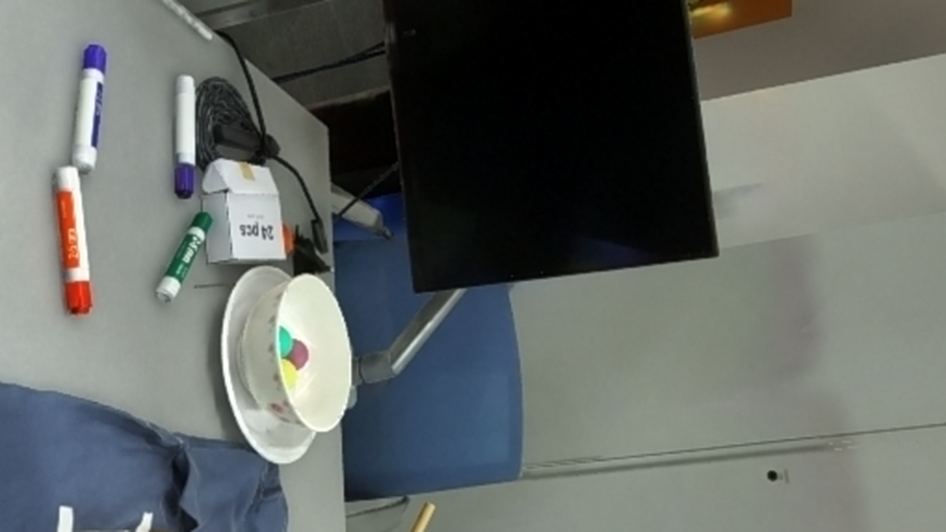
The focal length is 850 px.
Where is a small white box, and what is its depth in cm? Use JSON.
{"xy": [242, 226], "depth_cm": 93.3}
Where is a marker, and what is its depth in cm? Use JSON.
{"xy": [86, 160], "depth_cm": 73.0}
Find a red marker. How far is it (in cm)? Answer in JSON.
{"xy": [64, 201], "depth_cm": 70.3}
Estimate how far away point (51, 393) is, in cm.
66.9
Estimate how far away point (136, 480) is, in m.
0.75
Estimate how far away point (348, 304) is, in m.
1.62
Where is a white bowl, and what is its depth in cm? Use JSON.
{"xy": [311, 300], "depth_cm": 101.9}
